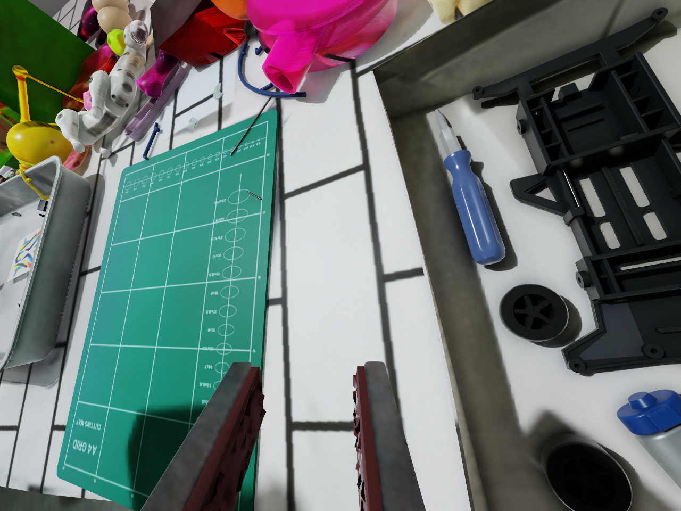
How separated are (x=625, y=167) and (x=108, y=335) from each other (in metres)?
0.39

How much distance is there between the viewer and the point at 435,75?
158mm

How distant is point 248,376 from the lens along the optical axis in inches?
2.77

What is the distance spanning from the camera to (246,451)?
0.205ft

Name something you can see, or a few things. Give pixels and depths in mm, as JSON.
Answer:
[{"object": "green cutting mat", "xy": [163, 225], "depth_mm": 265}, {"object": "black wheel", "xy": [594, 481], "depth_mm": 100}, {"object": "white toy horse", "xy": [97, 120], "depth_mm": 336}, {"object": "blue handled screwdriver", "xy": [486, 225], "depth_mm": 132}, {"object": "black plastic model chassis", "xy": [628, 112], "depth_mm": 122}]

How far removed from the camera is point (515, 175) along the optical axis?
14.5 cm

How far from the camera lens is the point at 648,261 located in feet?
0.38

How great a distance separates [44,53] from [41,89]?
51 mm

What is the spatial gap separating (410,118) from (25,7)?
22.42 inches

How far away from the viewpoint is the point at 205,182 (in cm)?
25.3

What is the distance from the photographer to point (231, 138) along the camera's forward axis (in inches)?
9.91

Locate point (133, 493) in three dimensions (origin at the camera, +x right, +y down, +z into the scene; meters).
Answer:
(-0.152, 0.174, 0.205)

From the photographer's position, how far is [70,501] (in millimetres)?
1159

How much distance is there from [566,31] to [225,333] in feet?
0.86

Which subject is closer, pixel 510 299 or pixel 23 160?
pixel 510 299

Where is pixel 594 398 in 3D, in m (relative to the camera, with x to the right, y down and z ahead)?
(0.103, 0.058, 0.113)

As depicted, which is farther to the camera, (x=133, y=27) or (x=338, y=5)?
(x=133, y=27)

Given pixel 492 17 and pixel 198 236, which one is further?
pixel 198 236
